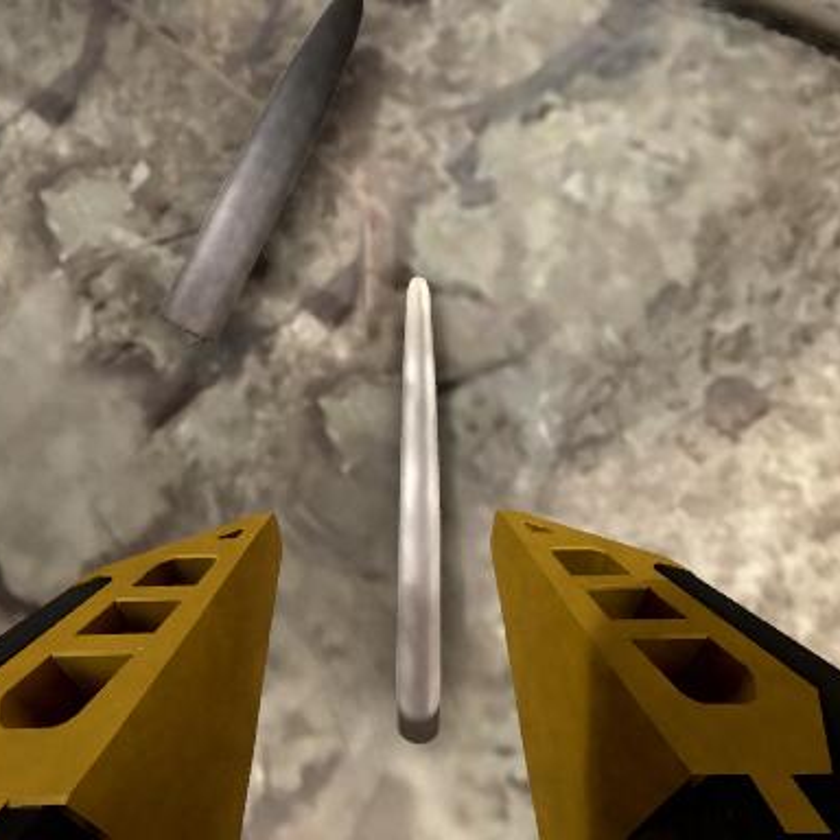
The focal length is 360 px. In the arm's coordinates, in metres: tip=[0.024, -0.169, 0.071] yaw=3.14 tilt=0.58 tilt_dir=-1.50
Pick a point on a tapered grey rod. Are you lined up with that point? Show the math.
Tapered grey rod: at (318, 82)
Where the gripper would land: (394, 489)
Error right in the image ≈ -0.026 m
Error up in the image ≈ 0.162 m
Image right, in the arm's axes = (cos(yaw), sin(yaw)) = (cos(3.14), sin(3.14)) = (-1.000, 0.002)
Image up, in the arm's axes = (-sin(yaw), cos(yaw)) = (-0.002, -1.000)
Move = error right · image right + error up · image up = -0.026 · (-1.000, 0.002) + 0.162 · (-0.002, -1.000) = (0.026, -0.162) m
New position = tip + move = (0.024, -0.169) + (0.026, -0.162) = (0.050, -0.331) m
Distance to move = √(0.026² + (-0.162)²) = 0.164 m
Lined up (within 0.02 m)? 0.164 ≥ 0.02, so no
